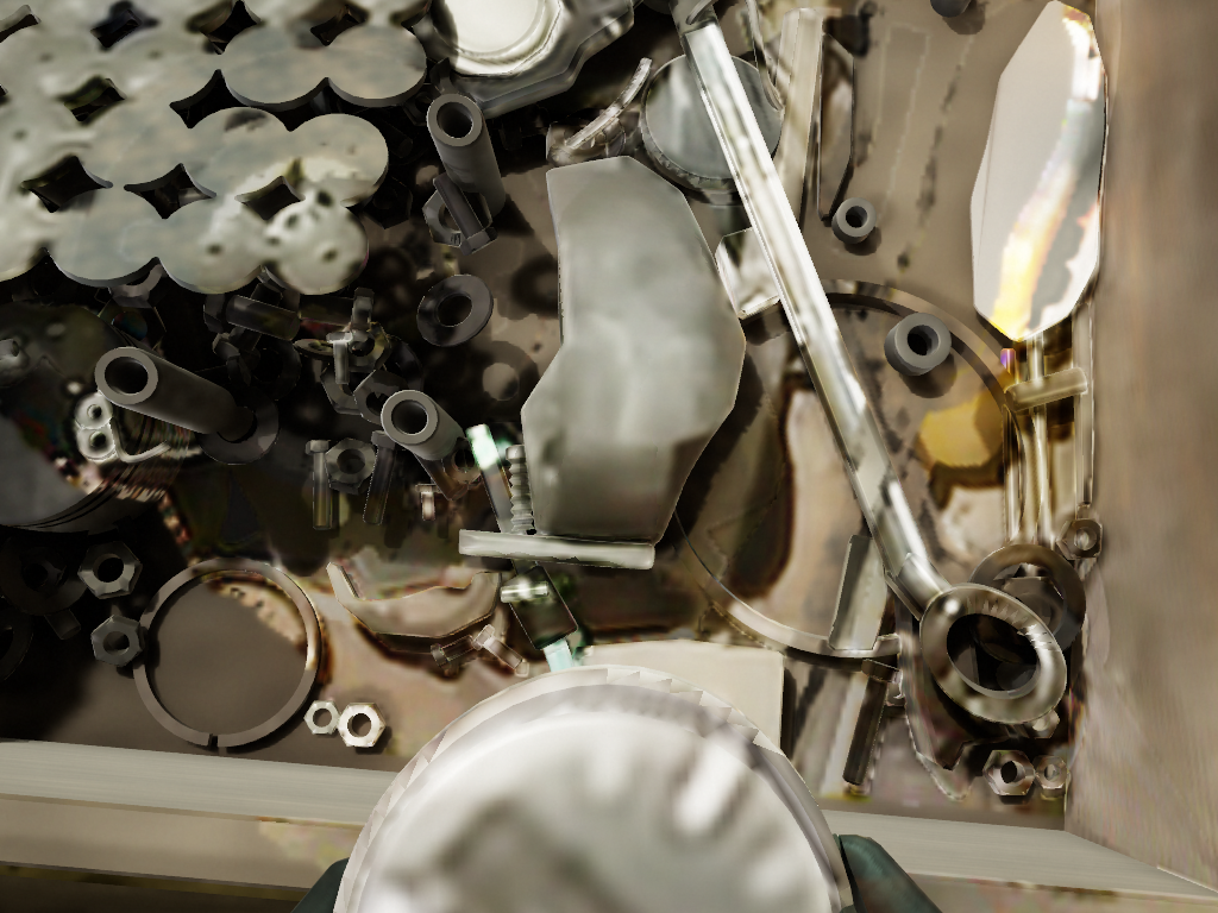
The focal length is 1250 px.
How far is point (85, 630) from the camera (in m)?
0.302
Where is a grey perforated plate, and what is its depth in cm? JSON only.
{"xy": [165, 39], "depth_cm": 27.2}
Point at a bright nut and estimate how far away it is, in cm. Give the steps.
Pixel: (344, 721)
Edge pixels: (336, 724), (386, 724)
Apparent size = 386 - 336 = 50 px
Physical size: about 1.2 cm
Depth = focal length * physical size / apparent size = 1250 * 1.2 / 50 = 30.0 cm
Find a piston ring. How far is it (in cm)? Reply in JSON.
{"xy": [149, 618], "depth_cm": 29.9}
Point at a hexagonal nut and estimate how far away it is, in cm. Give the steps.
Pixel: (1027, 768)
Edge pixels: (982, 772), (1034, 772)
Apparent size = 1034 - 982 = 52 px
Physical size: about 1.2 cm
Depth = focal length * physical size / apparent size = 1250 * 1.2 / 52 = 28.8 cm
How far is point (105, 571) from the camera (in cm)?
30.4
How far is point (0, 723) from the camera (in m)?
0.299
